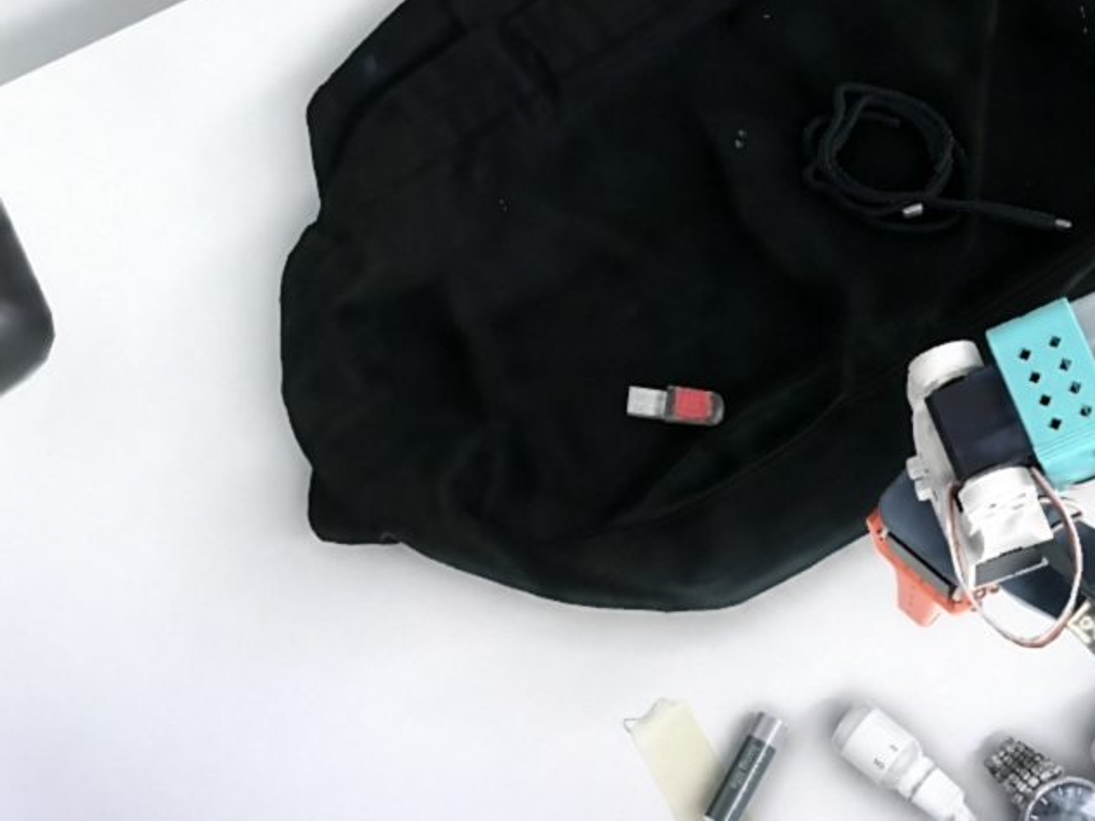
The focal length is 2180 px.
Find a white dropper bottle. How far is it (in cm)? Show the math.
Location: (886, 761)
Endpoints: (844, 718), (909, 772)
Span in the image = √((909 − 844)² + (772 − 718)²) = 85 px
Real span ≈ 3.3 cm
Distance from the camera = focal length × real span / span in the image = 2180 × 3.3 / 85 = 84.6 cm
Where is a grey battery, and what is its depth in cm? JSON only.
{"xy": [732, 804], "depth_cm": 87.0}
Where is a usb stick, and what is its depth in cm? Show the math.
Location: (709, 407)
Endpoints: (629, 400), (724, 409)
Span in the image = √((724 − 629)² + (409 − 400)²) = 95 px
Real span ≈ 4.1 cm
Distance from the camera = focal length × real span / span in the image = 2180 × 4.1 / 95 = 94.1 cm
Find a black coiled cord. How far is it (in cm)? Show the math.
Location: (825, 168)
Endpoints: (896, 233), (960, 147)
Span in the image = √((960 − 896)² + (233 − 147)²) = 107 px
Real span ≈ 4.8 cm
Distance from the camera = focal length × real span / span in the image = 2180 × 4.8 / 107 = 97.8 cm
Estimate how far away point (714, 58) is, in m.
0.939
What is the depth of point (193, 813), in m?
0.911
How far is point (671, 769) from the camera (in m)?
0.891
